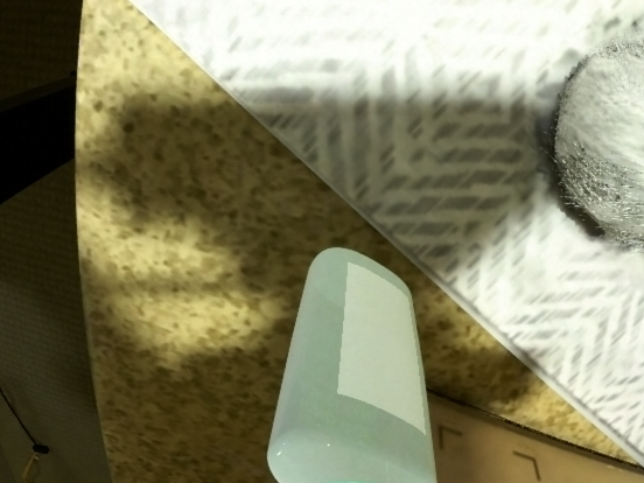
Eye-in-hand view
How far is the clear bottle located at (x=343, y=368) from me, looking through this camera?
11.6 centimetres
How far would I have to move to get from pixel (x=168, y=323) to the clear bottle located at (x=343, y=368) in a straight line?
11.7 centimetres
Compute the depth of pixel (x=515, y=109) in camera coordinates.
15.8 centimetres
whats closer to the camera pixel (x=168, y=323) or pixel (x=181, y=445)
pixel (x=168, y=323)
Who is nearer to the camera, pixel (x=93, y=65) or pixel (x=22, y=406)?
pixel (x=93, y=65)
